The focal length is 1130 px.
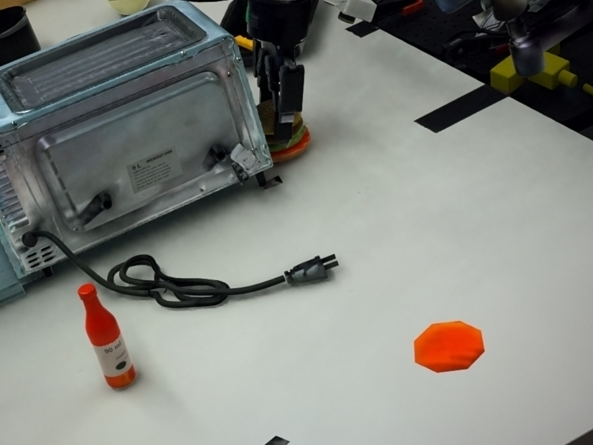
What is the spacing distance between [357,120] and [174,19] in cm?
27.1

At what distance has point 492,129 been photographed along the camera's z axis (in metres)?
1.343

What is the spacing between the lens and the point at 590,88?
1431mm

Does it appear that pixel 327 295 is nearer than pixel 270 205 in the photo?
Yes

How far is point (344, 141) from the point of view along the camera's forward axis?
140.6 cm

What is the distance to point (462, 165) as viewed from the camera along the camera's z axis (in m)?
1.292

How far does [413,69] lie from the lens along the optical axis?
1.526 meters

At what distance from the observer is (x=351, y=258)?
1193mm

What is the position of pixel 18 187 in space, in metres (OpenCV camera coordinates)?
(-0.301, -0.038, 1.224)

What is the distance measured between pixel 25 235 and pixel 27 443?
0.871 ft

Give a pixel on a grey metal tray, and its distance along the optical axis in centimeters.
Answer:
[23,93], 127.2 centimeters

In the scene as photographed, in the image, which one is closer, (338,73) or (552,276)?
(552,276)

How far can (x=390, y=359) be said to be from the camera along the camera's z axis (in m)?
1.044

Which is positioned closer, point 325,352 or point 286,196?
point 325,352

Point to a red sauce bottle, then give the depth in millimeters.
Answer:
(122, 372), 1093 millimeters

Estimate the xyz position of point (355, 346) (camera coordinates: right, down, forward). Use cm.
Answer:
(5.5, 11.7, 107.3)

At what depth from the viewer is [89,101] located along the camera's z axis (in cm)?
121.7

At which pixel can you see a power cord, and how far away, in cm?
(233,291), 117.6 cm

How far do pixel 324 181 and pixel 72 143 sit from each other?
11.93 inches

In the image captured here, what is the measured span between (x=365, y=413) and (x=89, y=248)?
1.580 feet
